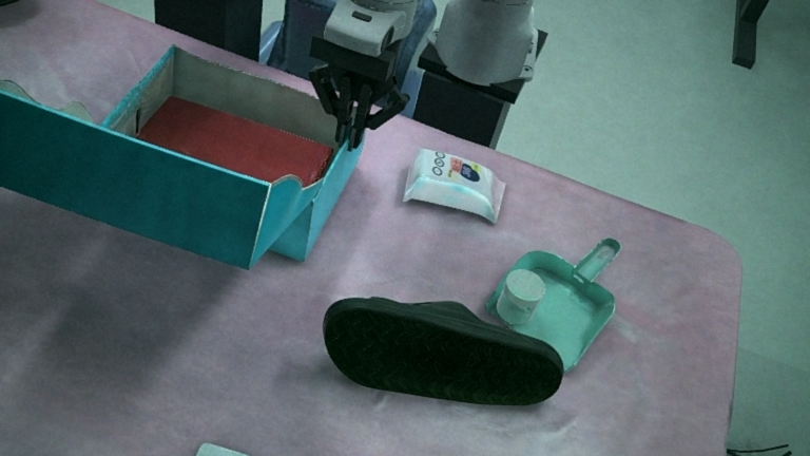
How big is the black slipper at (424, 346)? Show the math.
Physical span ≈ 26.8 cm
Edges: (322, 332), (564, 366)
Span in pixels = √((564 − 322)² + (366 − 332)²) = 244 px
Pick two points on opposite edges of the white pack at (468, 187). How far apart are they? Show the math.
Physical span ≈ 13.9 cm
Edges: (408, 173), (503, 196)
Span in pixels = √((503 − 408)² + (196 − 173)²) = 98 px
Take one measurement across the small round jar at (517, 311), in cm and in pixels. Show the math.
Physical span ≈ 4.5 cm
Edges: (497, 302), (531, 318)
Span in pixels = √((531 − 497)² + (318 − 302)²) = 38 px
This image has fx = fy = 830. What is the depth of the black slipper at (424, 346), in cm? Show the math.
Depth = focal length × physical span ÷ span in pixels = 830 × 26.8 ÷ 244 = 91.2 cm
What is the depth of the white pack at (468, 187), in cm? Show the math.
Depth = focal length × physical span ÷ span in pixels = 830 × 13.9 ÷ 98 = 117.7 cm
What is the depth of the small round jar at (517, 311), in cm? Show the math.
Depth = focal length × physical span ÷ span in pixels = 830 × 4.5 ÷ 38 = 98.3 cm
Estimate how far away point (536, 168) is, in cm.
124.1
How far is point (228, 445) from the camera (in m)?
0.855
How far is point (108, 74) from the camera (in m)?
1.210
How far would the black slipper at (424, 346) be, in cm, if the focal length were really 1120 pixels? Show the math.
Depth = focal length × physical span ÷ span in pixels = 1120 × 26.8 ÷ 244 = 123.0 cm
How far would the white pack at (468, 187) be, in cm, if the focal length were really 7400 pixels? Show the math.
Depth = focal length × physical span ÷ span in pixels = 7400 × 13.9 ÷ 98 = 1049.6 cm
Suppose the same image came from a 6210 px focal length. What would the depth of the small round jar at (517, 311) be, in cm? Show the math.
Depth = focal length × physical span ÷ span in pixels = 6210 × 4.5 ÷ 38 = 735.4 cm
